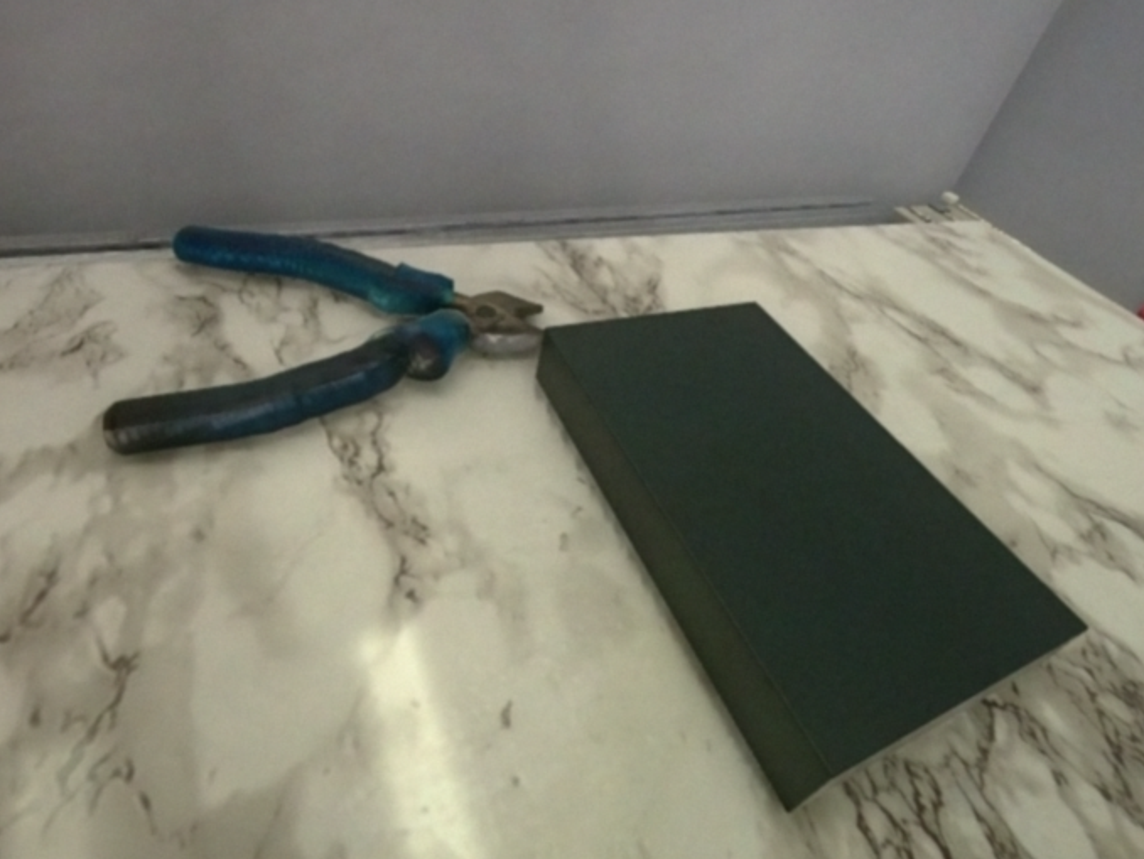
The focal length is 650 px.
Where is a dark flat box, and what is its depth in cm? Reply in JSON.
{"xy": [863, 596], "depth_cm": 17.5}
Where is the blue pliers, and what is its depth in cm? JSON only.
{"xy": [267, 402], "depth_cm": 20.1}
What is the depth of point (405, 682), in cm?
16.2
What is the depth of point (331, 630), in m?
0.168
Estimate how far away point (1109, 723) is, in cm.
19.1
